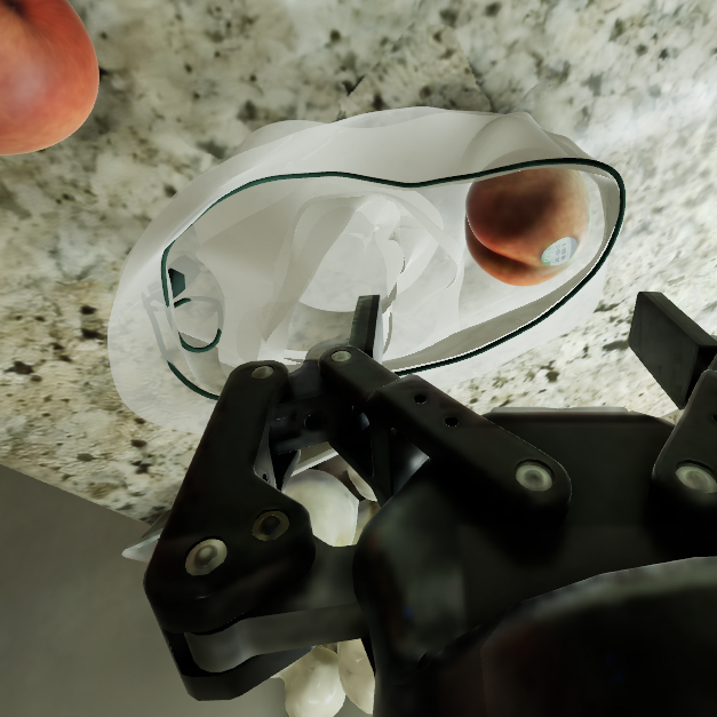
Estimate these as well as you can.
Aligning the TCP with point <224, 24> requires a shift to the left.
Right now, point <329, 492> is two hundred sixty-six millimetres from the gripper tips.
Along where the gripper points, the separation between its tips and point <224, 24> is fifty-one millimetres.
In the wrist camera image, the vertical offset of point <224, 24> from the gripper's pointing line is ninety-six millimetres up.
